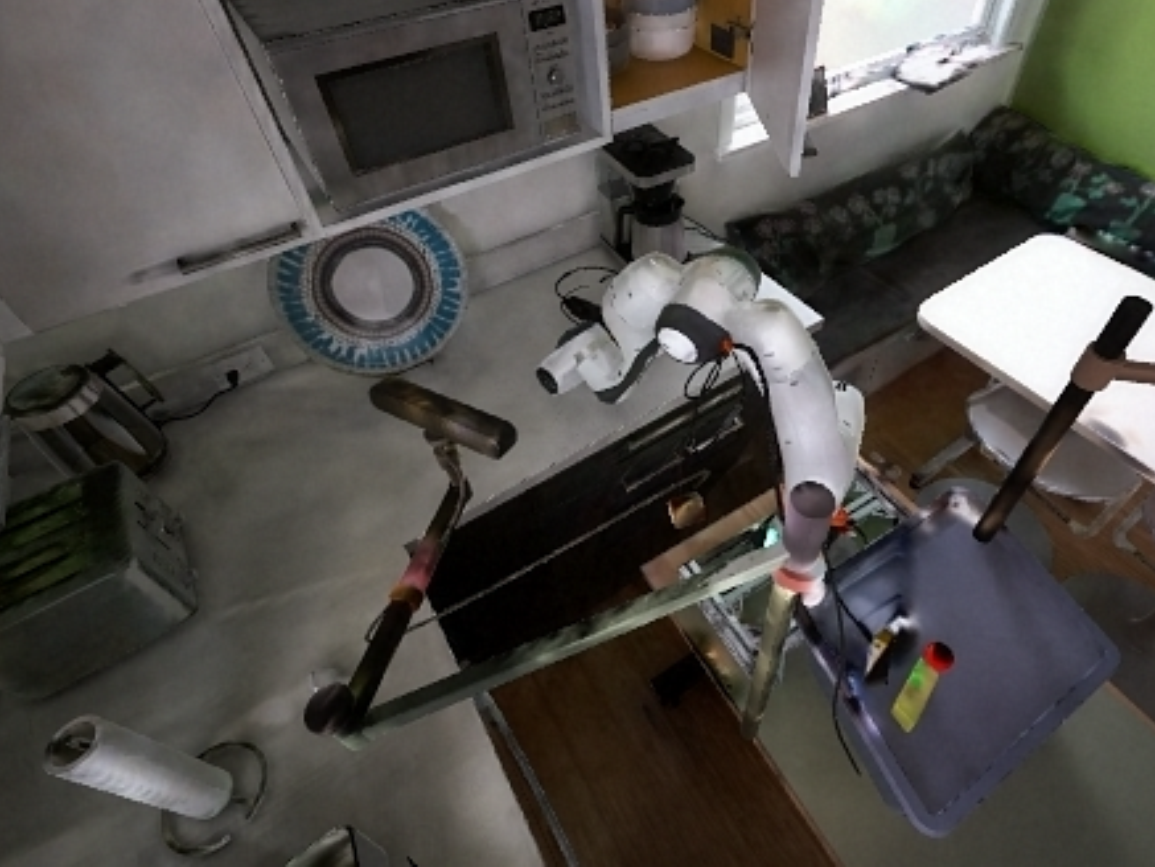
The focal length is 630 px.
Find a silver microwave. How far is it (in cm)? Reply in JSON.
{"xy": [326, 43], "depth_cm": 90.5}
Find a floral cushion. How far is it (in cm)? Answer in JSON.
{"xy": [796, 257], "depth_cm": 218.5}
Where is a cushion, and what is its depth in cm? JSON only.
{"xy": [1084, 188], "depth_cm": 245.1}
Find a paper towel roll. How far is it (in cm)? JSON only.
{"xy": [109, 770], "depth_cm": 72.8}
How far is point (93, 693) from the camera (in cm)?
102.6
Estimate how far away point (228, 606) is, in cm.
112.4
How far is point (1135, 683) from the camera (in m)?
1.813
